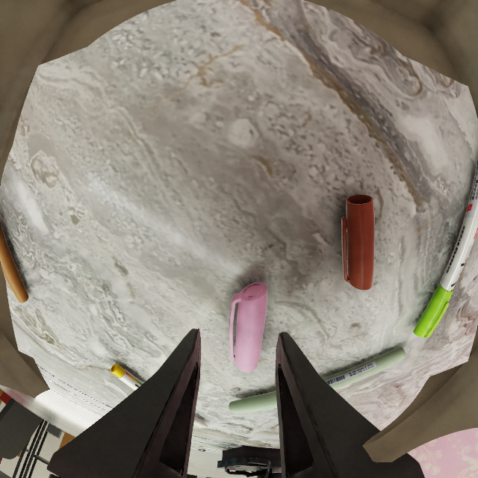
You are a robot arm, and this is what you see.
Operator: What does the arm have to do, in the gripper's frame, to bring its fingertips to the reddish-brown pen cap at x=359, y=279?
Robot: right 0.051 metres, then up 0.030 metres, then forward 0.006 metres
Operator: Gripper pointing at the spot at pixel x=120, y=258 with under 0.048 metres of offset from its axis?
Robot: no
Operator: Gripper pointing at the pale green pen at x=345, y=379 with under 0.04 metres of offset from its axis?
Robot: no
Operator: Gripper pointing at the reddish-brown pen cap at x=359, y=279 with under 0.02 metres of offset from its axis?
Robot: no
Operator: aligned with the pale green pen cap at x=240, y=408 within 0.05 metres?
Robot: no
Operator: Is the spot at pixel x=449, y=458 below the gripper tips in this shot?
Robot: yes
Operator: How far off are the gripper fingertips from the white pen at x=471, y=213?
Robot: 0.134 metres
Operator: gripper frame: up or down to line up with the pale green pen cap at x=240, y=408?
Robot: down
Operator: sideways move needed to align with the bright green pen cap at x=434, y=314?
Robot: right 0.120 metres
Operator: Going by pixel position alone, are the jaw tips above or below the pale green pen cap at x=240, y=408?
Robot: above
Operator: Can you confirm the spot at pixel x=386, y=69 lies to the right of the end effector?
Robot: yes
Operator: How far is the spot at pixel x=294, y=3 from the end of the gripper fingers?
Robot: 0.140 metres
